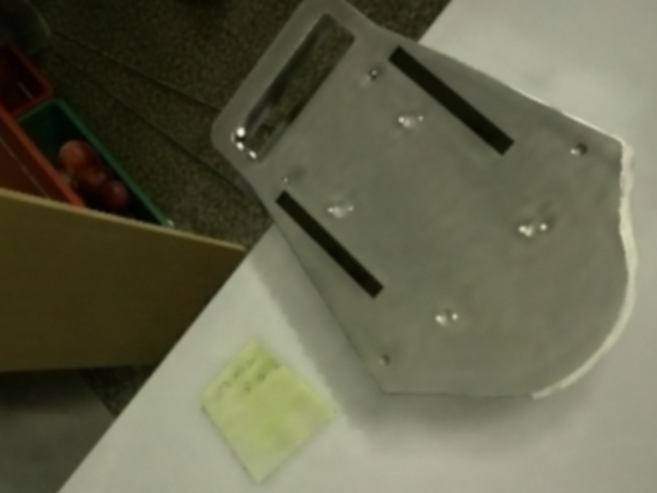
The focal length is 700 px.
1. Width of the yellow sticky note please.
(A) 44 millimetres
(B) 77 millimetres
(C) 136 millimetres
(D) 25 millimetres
B
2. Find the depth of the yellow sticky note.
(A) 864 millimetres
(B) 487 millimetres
B
